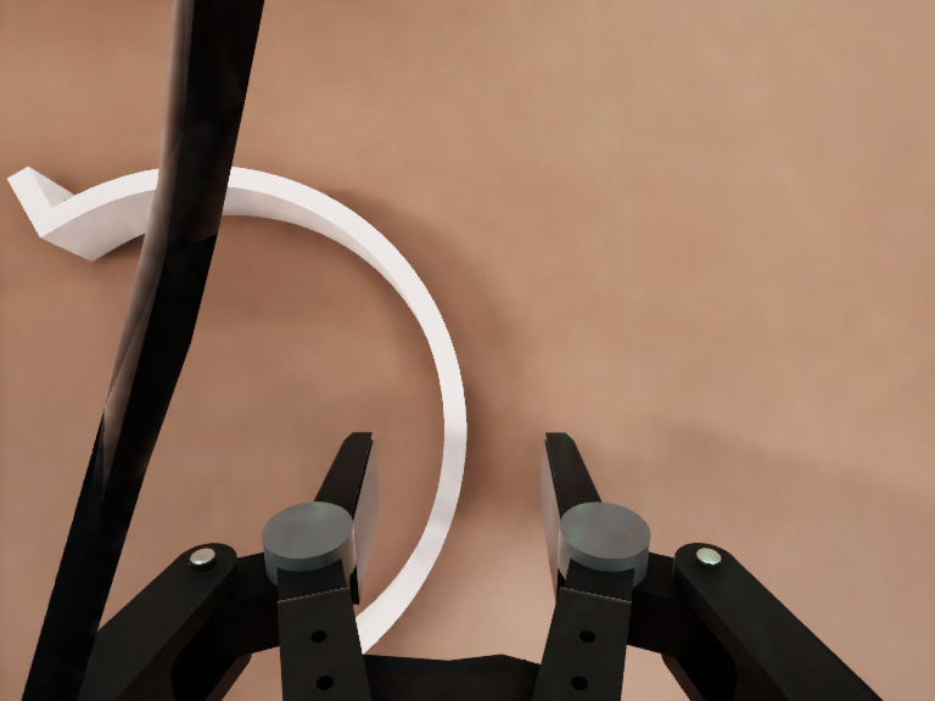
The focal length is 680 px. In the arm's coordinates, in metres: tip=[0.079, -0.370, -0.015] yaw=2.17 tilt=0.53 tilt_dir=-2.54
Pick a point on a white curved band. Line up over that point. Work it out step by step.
White curved band: at (375, 248)
Where the gripper would land: (459, 462)
Error right in the picture ~ -0.026 m
Error up in the picture ~ 0.063 m
Picture right, in the arm's axes = (cos(yaw), sin(yaw)) = (cos(2.17), sin(2.17)) = (-0.564, 0.826)
Picture up, in the arm's axes = (-sin(yaw), cos(yaw)) = (-0.826, -0.564)
Move = error right * picture right + error up * picture up = -0.026 * (-0.564, 0.826) + 0.063 * (-0.826, -0.564) = (-0.037, -0.057) m
New position = tip + move = (0.079, -0.370) + (-0.037, -0.057) = (0.042, -0.427) m
Distance to move = sqrt((-0.037)**2 + (-0.057)**2) = 0.068 m
Lined up to begin with (within 0.02 m)? 0.068 >= 0.02, so no
